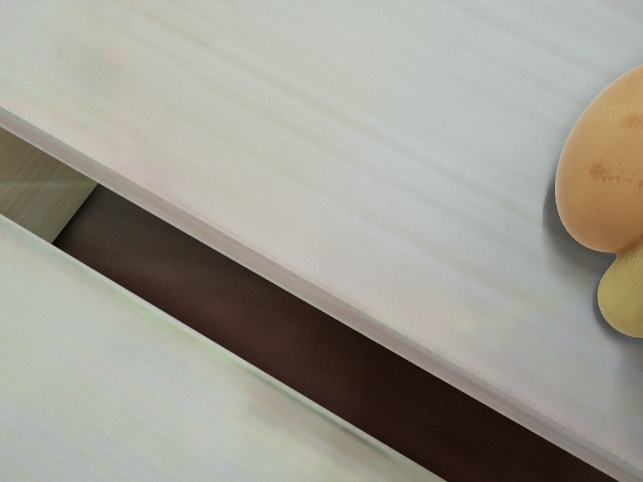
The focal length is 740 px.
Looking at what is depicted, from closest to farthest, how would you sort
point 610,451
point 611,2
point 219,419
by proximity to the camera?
point 610,451 < point 611,2 < point 219,419

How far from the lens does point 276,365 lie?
0.191 meters

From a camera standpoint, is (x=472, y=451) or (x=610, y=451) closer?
(x=610, y=451)

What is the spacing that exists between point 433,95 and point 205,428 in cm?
7.6

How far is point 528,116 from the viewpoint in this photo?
9.4 centimetres

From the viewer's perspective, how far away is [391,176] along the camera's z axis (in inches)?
3.53

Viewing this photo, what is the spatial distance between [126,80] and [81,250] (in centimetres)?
11.6

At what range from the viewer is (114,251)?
0.655 ft

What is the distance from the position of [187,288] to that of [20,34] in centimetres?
11.0

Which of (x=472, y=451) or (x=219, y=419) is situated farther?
(x=472, y=451)

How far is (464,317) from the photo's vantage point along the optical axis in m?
0.084

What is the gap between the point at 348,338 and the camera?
0.194 m

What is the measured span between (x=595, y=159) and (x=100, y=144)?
0.056 m

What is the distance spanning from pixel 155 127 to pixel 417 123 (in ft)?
0.107

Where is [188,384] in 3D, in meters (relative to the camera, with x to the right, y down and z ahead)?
(-0.025, 0.027, 0.138)

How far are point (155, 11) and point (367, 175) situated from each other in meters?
0.036

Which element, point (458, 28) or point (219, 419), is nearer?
point (458, 28)

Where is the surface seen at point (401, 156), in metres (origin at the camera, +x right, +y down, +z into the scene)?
(0.010, -0.010, 0.091)

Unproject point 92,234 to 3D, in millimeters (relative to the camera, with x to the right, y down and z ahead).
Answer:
(-63, -2, 201)

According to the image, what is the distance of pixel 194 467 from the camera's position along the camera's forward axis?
0.437ft

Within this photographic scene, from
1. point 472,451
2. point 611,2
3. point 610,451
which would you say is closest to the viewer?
point 610,451

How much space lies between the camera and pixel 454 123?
9.3cm

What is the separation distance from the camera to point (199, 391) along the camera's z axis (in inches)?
5.43
